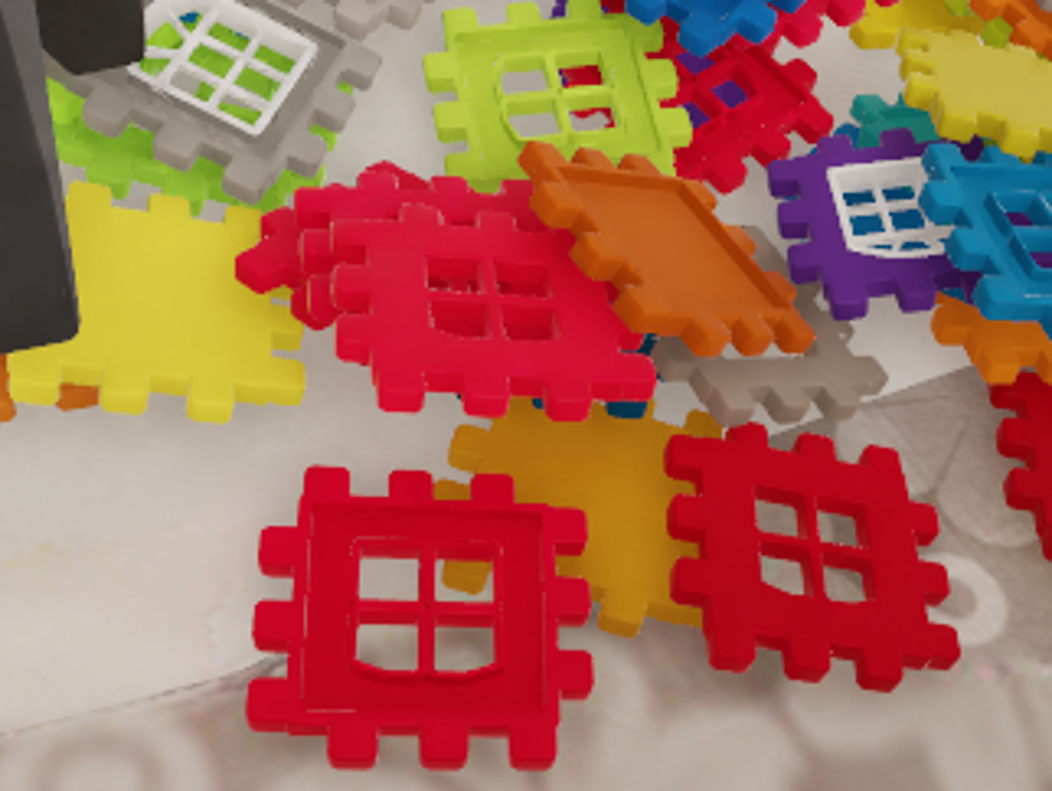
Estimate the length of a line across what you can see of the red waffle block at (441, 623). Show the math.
True span ≈ 4.9 cm
Edges: (255, 613), (557, 630)
Span in pixels = √((557 − 255)² + (630 − 613)²) = 302 px
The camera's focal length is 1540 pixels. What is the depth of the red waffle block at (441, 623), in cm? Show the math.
Depth = focal length × true span / span in pixels = 1540 × 4.9 / 302 = 25.0 cm
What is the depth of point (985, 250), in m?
0.308
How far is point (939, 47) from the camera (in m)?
0.358
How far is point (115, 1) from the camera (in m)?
0.275
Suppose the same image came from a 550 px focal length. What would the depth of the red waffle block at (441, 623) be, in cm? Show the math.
Depth = focal length × true span / span in pixels = 550 × 4.9 / 302 = 8.9 cm
